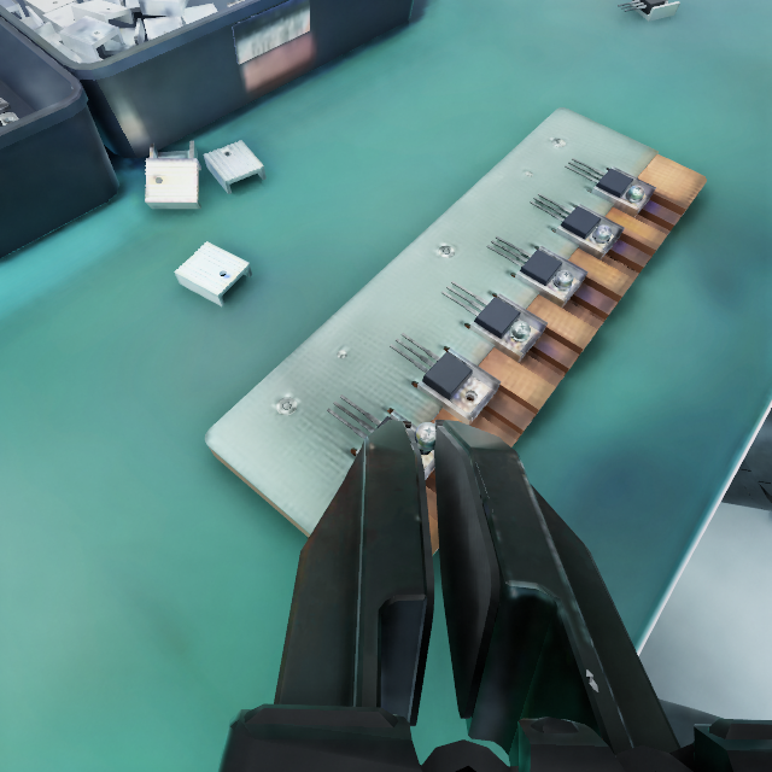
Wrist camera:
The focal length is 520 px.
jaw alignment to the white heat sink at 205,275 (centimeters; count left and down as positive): [6.3, -1.5]
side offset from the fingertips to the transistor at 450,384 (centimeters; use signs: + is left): -0.8
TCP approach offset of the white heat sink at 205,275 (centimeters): 6.2
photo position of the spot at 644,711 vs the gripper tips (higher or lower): lower
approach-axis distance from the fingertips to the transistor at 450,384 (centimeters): 2.9
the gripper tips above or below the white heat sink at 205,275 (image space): below
